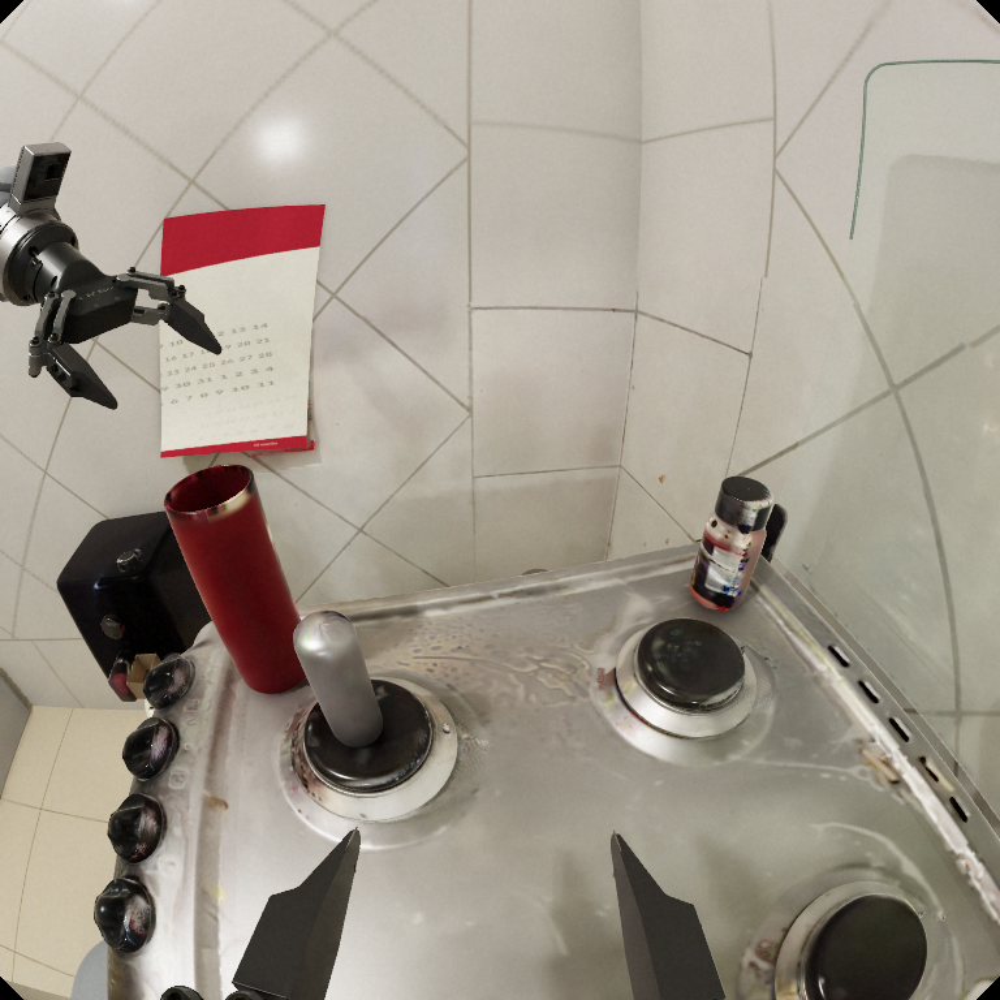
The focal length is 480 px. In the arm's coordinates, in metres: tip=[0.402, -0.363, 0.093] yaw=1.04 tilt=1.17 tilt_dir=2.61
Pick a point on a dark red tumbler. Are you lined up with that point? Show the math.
Dark red tumbler: at (224, 542)
Where the gripper would land if lowered vertically: (489, 906)
Gap right in the picture ~ -0.142 m
Gap up in the picture ~ 0.133 m
Picture right, in the arm's axes = (cos(yaw), sin(yaw)) = (cos(1.04), sin(1.04)) = (0.506, 0.862)
Picture up, in the arm's axes = (-sin(yaw), cos(yaw)) = (-0.862, 0.506)
Move = gap right * picture right + gap up * picture up = -0.142 * (0.506, 0.862) + 0.133 * (-0.862, 0.506) = (-0.186, -0.055) m
New position = tip + move = (0.402, -0.363) + (-0.186, -0.055) = (0.216, -0.418) m
Length of the move = sqrt((-0.186)**2 + (-0.055)**2) = 0.194 m
Lined up (within 0.02 m)? 0.194 >= 0.02, so no
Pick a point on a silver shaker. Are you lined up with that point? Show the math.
Silver shaker: at (340, 699)
Where the gripper would land if lowered vertically: (489, 906)
Gap right in the picture ~ -0.070 m
Gap up in the picture ~ 0.077 m
Picture right, in the arm's axes = (cos(yaw), sin(yaw)) = (cos(1.04), sin(1.04)) = (0.506, 0.862)
Picture up, in the arm's axes = (-sin(yaw), cos(yaw)) = (-0.862, 0.506)
Move = gap right * picture right + gap up * picture up = -0.070 * (0.506, 0.862) + 0.077 * (-0.862, 0.506) = (-0.102, -0.021) m
New position = tip + move = (0.402, -0.363) + (-0.102, -0.021) = (0.300, -0.384) m
Length of the move = sqrt((-0.102)**2 + (-0.021)**2) = 0.104 m
Lined up (within 0.02 m)? 0.104 >= 0.02, so no
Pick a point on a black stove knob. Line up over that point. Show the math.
Black stove knob: at (137, 819)
Where the gripper would land if lowered vertically: (489, 906)
Gap right in the picture ~ -0.200 m
Gap up in the picture ~ 0.005 m
Picture right, in the arm's axes = (cos(yaw), sin(yaw)) = (cos(1.04), sin(1.04)) = (0.506, 0.862)
Picture up, in the arm's axes = (-sin(yaw), cos(yaw)) = (-0.862, 0.506)
Move = gap right * picture right + gap up * picture up = -0.200 * (0.506, 0.862) + 0.005 * (-0.862, 0.506) = (-0.106, -0.170) m
New position = tip + move = (0.402, -0.363) + (-0.106, -0.170) = (0.296, -0.533) m
Length of the move = sqrt((-0.106)**2 + (-0.170)**2) = 0.200 m
Lined up before the move (within 0.02 m)? 0.200 >= 0.02, so no
